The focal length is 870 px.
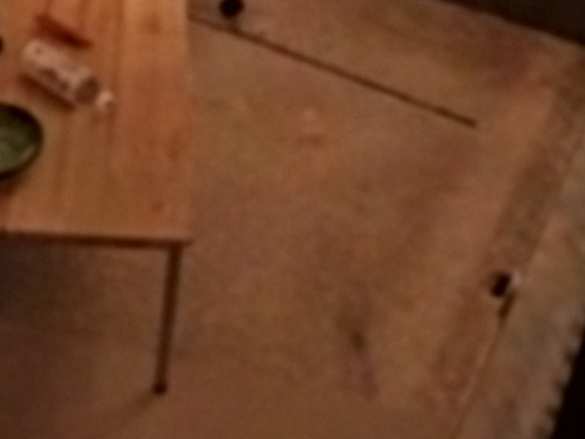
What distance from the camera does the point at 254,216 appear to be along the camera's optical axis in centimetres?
208.1

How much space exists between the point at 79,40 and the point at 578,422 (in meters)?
1.10

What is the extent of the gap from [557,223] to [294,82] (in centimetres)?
109.5

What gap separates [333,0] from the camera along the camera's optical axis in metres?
2.87

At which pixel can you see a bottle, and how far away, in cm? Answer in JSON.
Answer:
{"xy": [78, 79], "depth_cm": 150.7}

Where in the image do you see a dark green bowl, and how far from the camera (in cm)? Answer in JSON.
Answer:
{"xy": [14, 138], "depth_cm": 143.4}

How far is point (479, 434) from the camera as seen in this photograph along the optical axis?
1.25 metres

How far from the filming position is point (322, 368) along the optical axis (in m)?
1.81

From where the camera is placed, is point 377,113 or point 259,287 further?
point 377,113

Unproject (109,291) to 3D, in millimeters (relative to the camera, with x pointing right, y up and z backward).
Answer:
(-392, -155, -1838)

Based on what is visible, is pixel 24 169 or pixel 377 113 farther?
pixel 377 113

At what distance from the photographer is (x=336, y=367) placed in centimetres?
182.0

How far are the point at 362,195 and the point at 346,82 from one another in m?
0.48

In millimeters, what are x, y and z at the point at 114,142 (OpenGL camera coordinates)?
(-313, 134, -1498)

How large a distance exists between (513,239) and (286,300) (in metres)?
0.61

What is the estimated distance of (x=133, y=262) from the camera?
1.91 meters

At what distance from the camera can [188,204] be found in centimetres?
142.3

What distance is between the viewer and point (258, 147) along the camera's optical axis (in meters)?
2.27
